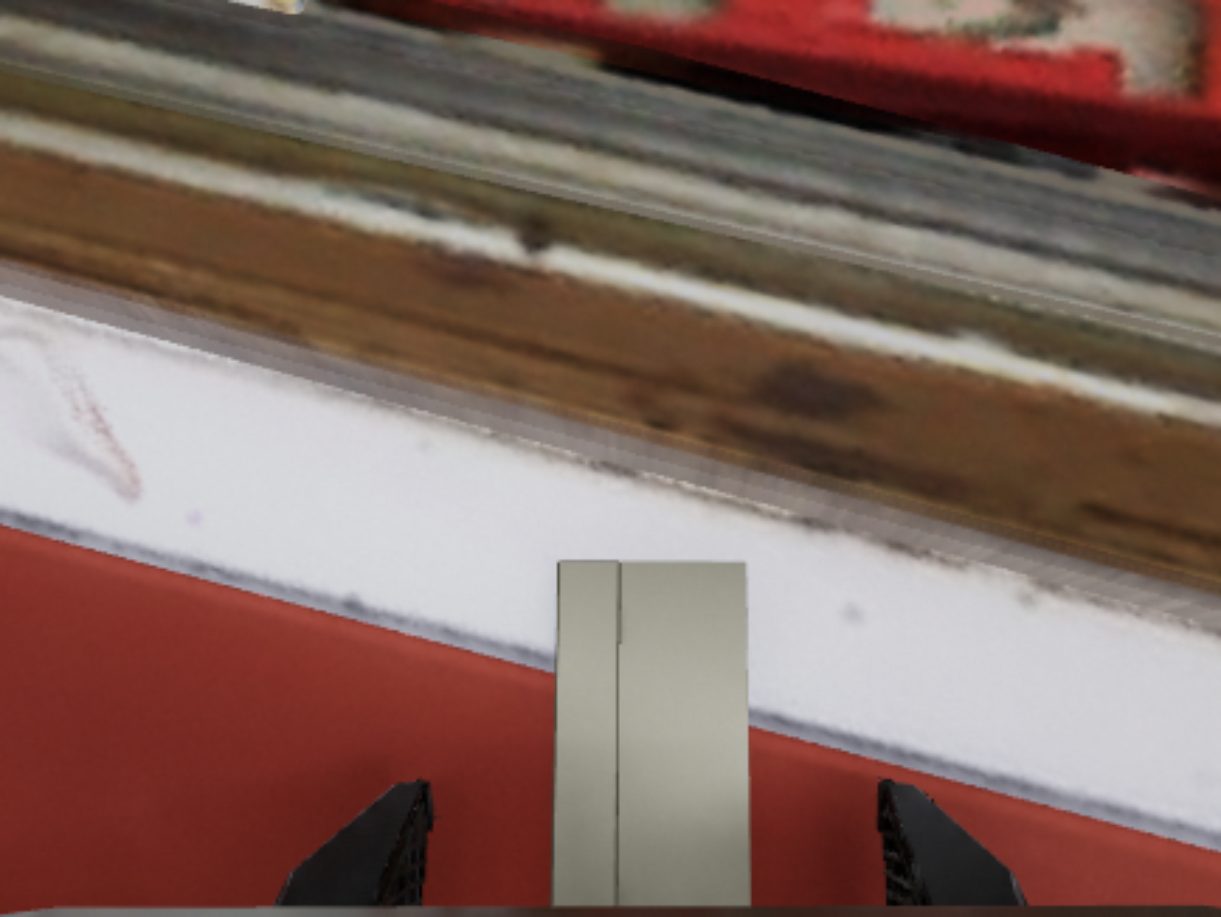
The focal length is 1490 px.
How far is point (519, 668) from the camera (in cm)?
15.2
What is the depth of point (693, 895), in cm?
14.6
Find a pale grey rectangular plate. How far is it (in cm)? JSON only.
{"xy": [645, 628], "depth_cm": 15.2}
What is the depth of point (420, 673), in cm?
15.2
